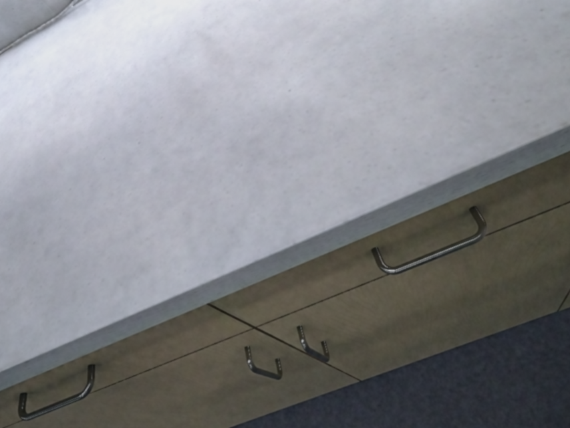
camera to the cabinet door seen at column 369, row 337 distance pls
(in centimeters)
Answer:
66.2 centimetres
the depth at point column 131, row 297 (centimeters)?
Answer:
34.7 centimetres
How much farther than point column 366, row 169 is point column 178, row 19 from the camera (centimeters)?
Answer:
22.1 centimetres
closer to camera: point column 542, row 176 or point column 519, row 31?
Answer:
Point column 519, row 31
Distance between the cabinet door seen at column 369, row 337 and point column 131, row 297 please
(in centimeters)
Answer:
43.3 centimetres
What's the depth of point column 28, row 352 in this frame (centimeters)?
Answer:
36.5 centimetres
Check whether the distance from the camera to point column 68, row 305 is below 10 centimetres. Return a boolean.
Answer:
False
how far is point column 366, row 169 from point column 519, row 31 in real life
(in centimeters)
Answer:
16.3 centimetres
